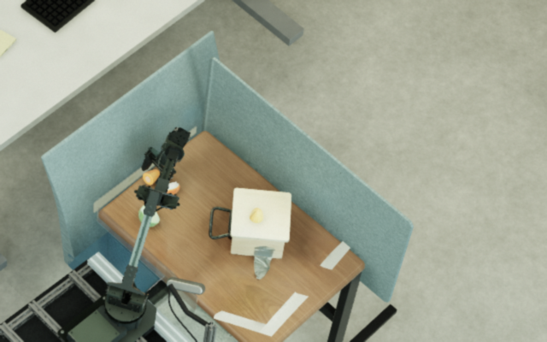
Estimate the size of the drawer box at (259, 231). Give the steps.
True size ≈ 22.6 cm
Edges: (256, 278), (263, 190)
Size in pixels = √((263 - 256)² + (278 - 190)²) = 88 px
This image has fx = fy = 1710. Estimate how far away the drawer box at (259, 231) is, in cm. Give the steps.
Distance from the camera = focal length × true size / size in pixels = 1710 × 22.6 / 88 = 439.2 cm
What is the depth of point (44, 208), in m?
5.208
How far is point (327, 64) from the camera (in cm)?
563.2
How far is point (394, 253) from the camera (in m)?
4.321
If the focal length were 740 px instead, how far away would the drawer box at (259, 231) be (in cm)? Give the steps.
Distance from the camera = focal length × true size / size in pixels = 740 × 22.6 / 88 = 190.0 cm
